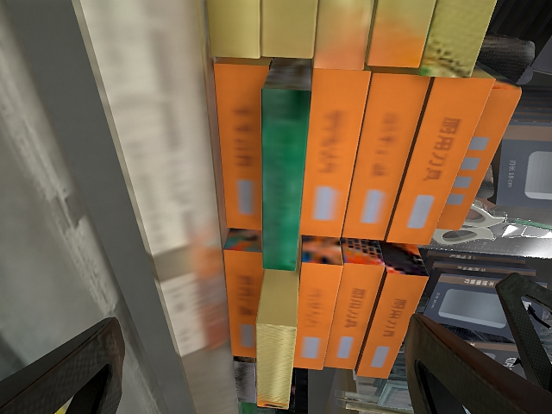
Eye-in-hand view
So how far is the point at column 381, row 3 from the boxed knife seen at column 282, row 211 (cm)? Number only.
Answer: 10.7
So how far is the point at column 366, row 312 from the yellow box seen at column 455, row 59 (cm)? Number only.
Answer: 18.1
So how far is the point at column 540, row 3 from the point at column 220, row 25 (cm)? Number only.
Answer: 37.3
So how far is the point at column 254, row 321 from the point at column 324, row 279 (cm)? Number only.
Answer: 7.8
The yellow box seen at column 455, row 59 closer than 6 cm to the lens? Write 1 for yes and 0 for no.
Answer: 0
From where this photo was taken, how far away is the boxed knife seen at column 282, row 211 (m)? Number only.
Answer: 0.174
